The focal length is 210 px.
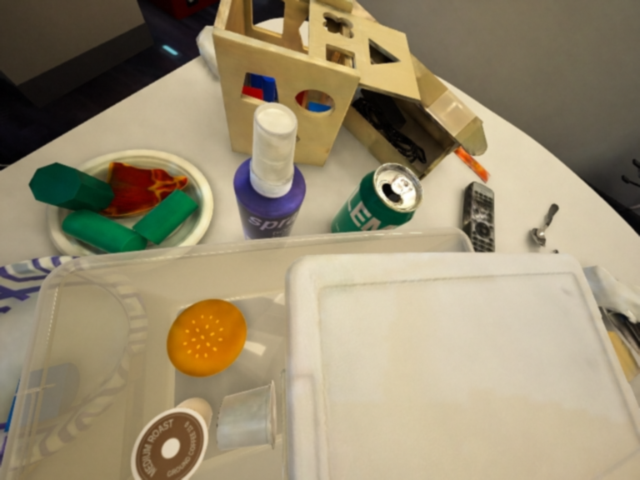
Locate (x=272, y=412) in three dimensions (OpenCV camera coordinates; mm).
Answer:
(-42, 151, 185)

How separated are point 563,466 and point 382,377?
0.166 metres

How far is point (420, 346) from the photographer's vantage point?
0.491ft

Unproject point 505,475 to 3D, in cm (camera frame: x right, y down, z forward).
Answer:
(12.5, 15.9, 14.2)

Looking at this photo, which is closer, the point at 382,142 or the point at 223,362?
the point at 223,362

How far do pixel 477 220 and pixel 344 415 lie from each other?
372 millimetres

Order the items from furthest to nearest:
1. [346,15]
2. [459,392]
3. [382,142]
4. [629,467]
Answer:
[382,142] > [346,15] > [629,467] > [459,392]

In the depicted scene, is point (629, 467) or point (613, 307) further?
point (613, 307)

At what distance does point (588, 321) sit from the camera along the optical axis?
8.50 inches

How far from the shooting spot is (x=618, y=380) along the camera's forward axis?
7.95 inches

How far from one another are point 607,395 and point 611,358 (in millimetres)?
36

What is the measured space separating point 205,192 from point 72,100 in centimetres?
145.2

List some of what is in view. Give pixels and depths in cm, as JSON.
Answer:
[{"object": "toy bun", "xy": [203, 337], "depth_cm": 20.1}, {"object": "green soda can", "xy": [375, 207], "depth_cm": 19.9}, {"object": "green cylinder", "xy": [177, 207], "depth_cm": 23.0}, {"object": "laptop charger", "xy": [384, 110], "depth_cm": 36.1}, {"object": "cup", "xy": [173, 440], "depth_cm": 15.8}]

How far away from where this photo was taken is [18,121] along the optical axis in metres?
0.934

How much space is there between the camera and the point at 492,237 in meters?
0.353

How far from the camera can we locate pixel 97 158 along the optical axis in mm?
239

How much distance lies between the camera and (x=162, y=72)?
121.3cm

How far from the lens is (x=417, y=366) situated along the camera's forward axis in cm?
14.5
